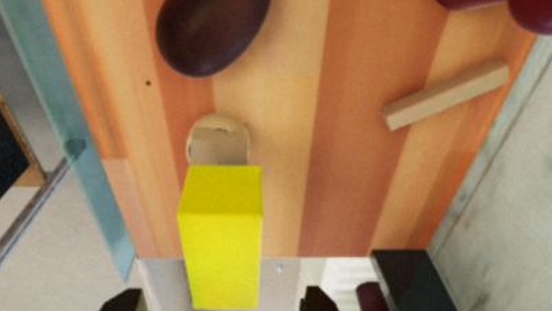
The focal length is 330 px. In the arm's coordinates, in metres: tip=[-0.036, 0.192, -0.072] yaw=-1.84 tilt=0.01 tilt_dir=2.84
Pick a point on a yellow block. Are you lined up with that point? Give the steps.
Yellow block: at (221, 203)
Where the gripper would land: (224, 272)
Error right in the picture: about 0.000 m
Error up in the picture: about 0.031 m
Picture right, in the arm's axes = (cos(yaw), sin(yaw)) = (cos(-1.84), sin(-1.84)) = (-0.266, -0.964)
Picture up, in the arm's axes = (-sin(yaw), cos(yaw)) = (0.964, -0.266)
Move = error right * picture right + error up * picture up = 0.000 * (-0.266, -0.964) + 0.031 * (0.964, -0.266) = (0.030, -0.008) m
Goal = tip + move = (-0.036, 0.192) + (0.030, -0.008) = (-0.006, 0.184) m
Distance to move = sqrt(0.030^2 + (-0.008)^2) = 0.031 m
Lined up (within 0.02 m)? 0.031 >= 0.02, so no
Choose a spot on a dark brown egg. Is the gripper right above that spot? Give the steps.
Dark brown egg: at (195, 20)
Where the gripper would land: (224, 272)
Error right in the picture: about -0.012 m
Error up in the picture: about 0.076 m
Picture right, in the arm's axes = (cos(yaw), sin(yaw)) = (cos(-1.84), sin(-1.84)) = (-0.266, -0.964)
Picture up, in the arm's axes = (-sin(yaw), cos(yaw)) = (0.964, -0.266)
Move = error right * picture right + error up * picture up = -0.012 * (-0.266, -0.964) + 0.076 * (0.964, -0.266) = (0.076, -0.009) m
Goal = tip + move = (-0.036, 0.192) + (0.076, -0.009) = (0.040, 0.183) m
Distance to move = sqrt(0.076^2 + (-0.009)^2) = 0.077 m
Lined up (within 0.02 m)? 0.077 >= 0.02, so no
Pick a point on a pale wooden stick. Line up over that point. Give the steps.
Pale wooden stick: at (427, 104)
Where the gripper would land: (224, 272)
Error right in the picture: about 0.106 m
Error up in the picture: about 0.027 m
Picture right, in the arm's axes = (cos(yaw), sin(yaw)) = (cos(-1.84), sin(-1.84)) = (-0.266, -0.964)
Picture up, in the arm's axes = (-sin(yaw), cos(yaw)) = (0.964, -0.266)
Move = error right * picture right + error up * picture up = 0.106 * (-0.266, -0.964) + 0.027 * (0.964, -0.266) = (-0.002, -0.109) m
Goal = tip + move = (-0.036, 0.192) + (-0.002, -0.109) = (-0.038, 0.083) m
Distance to move = sqrt((-0.002)^2 + (-0.109)^2) = 0.109 m
Already lined up (within 0.02 m)? 0.109 >= 0.02, so no
